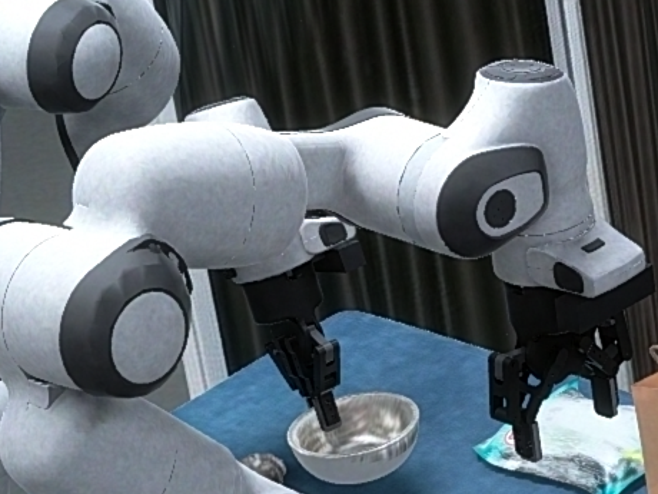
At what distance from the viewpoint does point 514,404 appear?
116.83 inches

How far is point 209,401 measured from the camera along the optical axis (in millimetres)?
3896

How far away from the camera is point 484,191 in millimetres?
2831

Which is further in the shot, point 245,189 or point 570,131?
point 570,131

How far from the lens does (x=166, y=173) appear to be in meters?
2.628

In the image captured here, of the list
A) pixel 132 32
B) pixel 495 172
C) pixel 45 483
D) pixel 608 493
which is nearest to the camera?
pixel 45 483

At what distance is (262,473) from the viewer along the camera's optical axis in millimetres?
3709

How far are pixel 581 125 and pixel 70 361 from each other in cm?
55.3

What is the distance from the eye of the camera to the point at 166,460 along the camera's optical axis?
267.1 cm

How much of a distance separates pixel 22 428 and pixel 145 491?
0.104 meters

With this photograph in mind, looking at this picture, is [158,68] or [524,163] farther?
[158,68]

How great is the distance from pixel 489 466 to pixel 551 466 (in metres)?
0.085

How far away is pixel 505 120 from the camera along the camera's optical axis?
2.865 meters

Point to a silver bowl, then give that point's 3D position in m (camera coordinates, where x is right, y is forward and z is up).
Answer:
(394, 421), at (0.066, 3.652, -0.177)

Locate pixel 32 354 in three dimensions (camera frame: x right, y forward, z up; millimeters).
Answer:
(-213, 2594, -77)

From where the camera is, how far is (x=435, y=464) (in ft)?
12.090

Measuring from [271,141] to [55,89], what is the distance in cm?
47.5

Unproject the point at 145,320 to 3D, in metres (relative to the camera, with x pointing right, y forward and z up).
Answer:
(-0.130, 2.554, -0.052)
